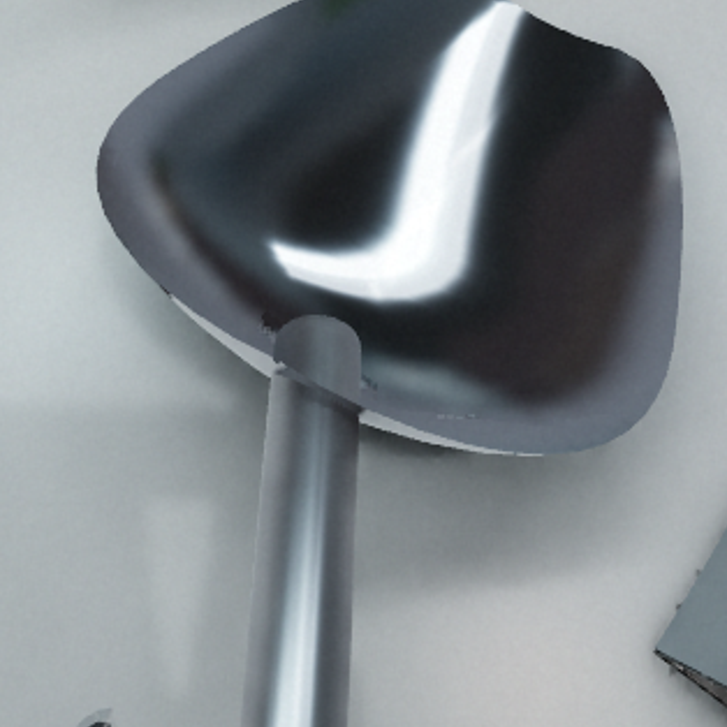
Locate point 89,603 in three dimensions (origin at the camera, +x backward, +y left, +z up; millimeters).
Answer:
(-176, 67, -57)

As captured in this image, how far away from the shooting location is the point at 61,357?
19.3 centimetres

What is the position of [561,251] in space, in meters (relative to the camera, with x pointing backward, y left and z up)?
(-0.197, -0.050, 0.030)

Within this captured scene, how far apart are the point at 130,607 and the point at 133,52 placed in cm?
16.1

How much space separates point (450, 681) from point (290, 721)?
0.263 feet

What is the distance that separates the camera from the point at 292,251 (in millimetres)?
199

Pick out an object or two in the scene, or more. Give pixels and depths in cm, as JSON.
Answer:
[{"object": "metal scoop", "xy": [443, 160], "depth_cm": 21.2}]

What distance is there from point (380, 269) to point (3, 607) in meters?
0.128

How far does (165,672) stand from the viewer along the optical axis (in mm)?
172

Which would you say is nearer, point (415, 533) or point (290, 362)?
point (290, 362)

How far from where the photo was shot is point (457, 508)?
0.186m

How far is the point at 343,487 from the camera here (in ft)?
0.429

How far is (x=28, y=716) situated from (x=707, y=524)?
179 millimetres

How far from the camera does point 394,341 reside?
0.194 metres

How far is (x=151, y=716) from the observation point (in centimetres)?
16.9

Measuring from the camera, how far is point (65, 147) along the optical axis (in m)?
0.211
